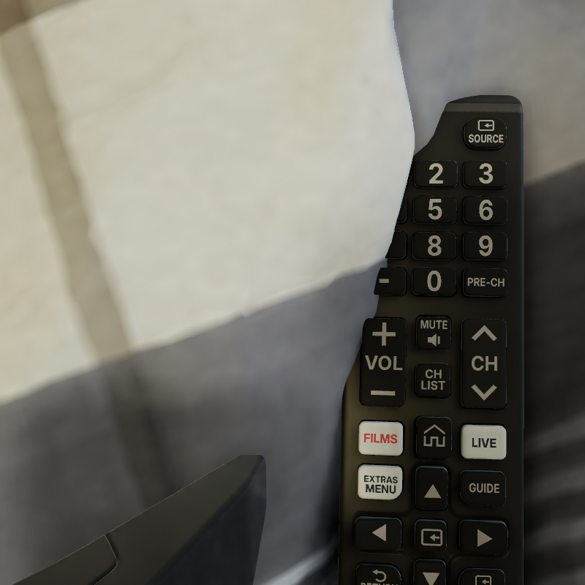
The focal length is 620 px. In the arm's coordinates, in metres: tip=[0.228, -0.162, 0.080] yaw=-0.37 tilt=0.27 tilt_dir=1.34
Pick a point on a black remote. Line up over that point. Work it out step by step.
Black remote: pixel (421, 462)
Going straight down, the gripper lands at: (420, 444)
Offset right in the image ≈ 0.000 m
Offset up in the image ≈ -0.004 m
Image right, in the arm's axes = (cos(yaw), sin(yaw)) = (cos(-0.37), sin(-0.37)) = (0.932, -0.362)
Image up, in the arm's axes = (-sin(yaw), cos(yaw)) = (0.362, 0.932)
Move = offset right · image right + offset up · image up = 0.000 · (0.932, -0.362) + (-0.004) · (0.362, 0.932) = (-0.001, -0.004) m
Goal = tip + move = (0.228, -0.162) + (-0.001, -0.004) = (0.227, -0.166) m
Length of the move = √((-0.001)² + (-0.004)²) = 0.004 m
Lined up to begin with (within 0.02 m)? 0.004 < 0.02, so yes
